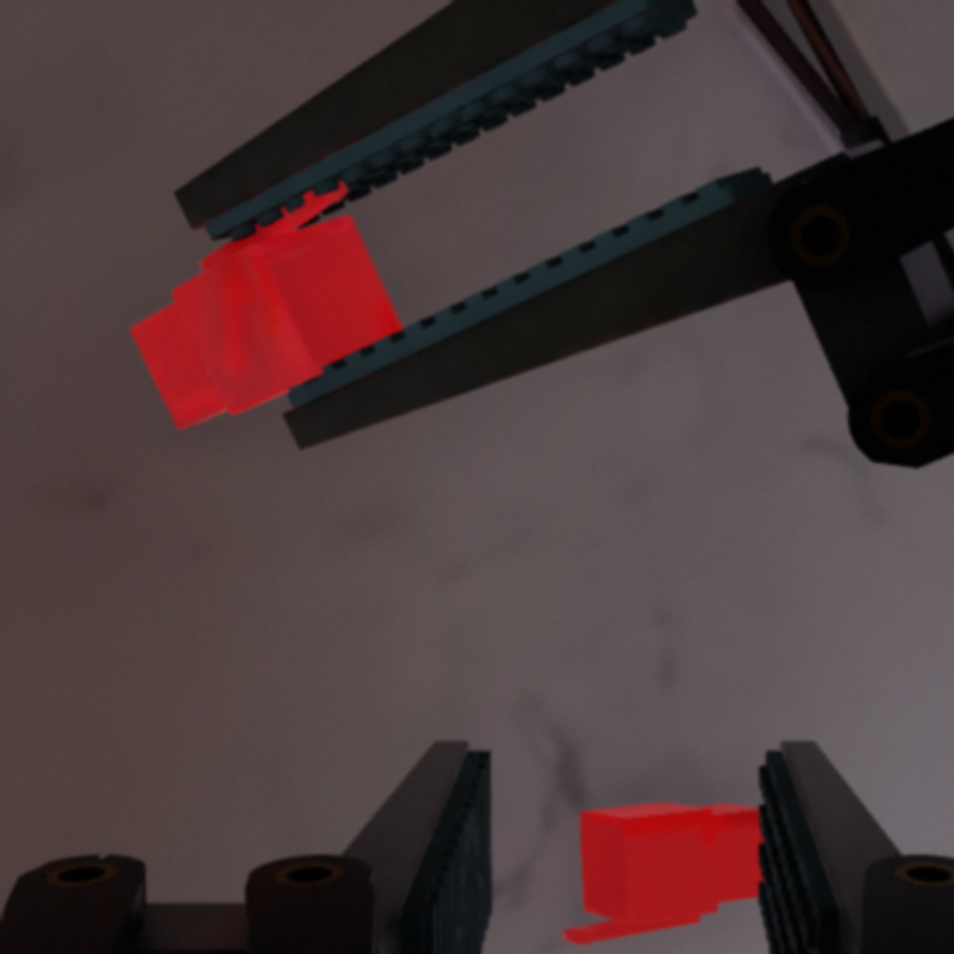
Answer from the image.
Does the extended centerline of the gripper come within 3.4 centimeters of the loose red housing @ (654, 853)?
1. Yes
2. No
1. Yes
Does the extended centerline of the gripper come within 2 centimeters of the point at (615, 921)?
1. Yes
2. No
2. No
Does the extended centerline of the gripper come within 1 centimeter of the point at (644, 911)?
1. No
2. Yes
1. No
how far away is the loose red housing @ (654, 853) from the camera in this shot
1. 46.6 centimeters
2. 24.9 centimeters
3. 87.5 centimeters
2. 24.9 centimeters
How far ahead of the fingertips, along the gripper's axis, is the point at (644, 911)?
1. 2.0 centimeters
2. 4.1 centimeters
2. 4.1 centimeters
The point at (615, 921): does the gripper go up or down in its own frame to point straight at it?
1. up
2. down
2. down
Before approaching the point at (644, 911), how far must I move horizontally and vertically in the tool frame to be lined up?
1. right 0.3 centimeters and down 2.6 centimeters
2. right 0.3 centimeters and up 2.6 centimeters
1. right 0.3 centimeters and down 2.6 centimeters
